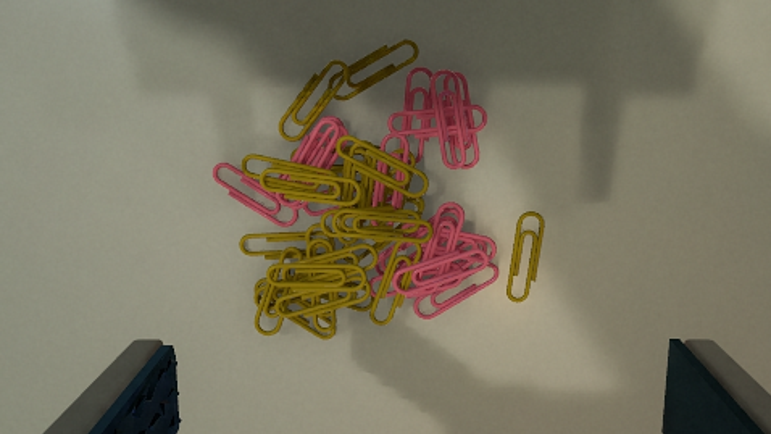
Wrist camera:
Estimate the straight-line distance from the gripper tips to the pink paper clip seen at (x=307, y=142). Use meters. Tell me briefly.
Around 0.077 meters to the pink paper clip seen at (x=307, y=142).
How far must the arm move sideways so the gripper is aligned with the yellow paper clip seen at (x=534, y=260), in meters? Tell me briefly.
0.035 meters right or so.
Project the fingertip-to-yellow paper clip seen at (x=534, y=260) vector onto the approach axis: how long is it, in meters? Tell me briefly.
Approximately 0.063 meters.
Gripper frame: the spot at pixel (x=373, y=217)'s up/down offset from the tool axis, in meters? Tell me briefly.
Around 0.017 meters up, I think.
Which side of the fingers is the spot at pixel (x=289, y=317) on, and how far over, in meters? Tell me briefly.
Approximately 0.039 meters left.
From fingertips to the spot at pixel (x=466, y=236), what's the distance, in meters? Tell me briefly.
0.062 meters in a straight line.
Give the along-axis distance from the fingertip plane to the spot at pixel (x=373, y=217). Use meters. Tell me briefly.
0.054 meters in the pointing direction.
